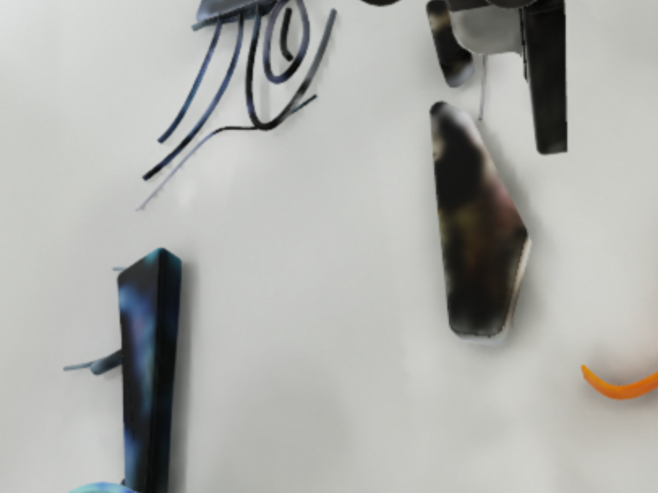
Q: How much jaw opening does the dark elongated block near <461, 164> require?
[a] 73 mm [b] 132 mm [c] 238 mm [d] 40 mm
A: [d] 40 mm
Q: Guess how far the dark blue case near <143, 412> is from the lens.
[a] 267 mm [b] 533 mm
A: [a] 267 mm
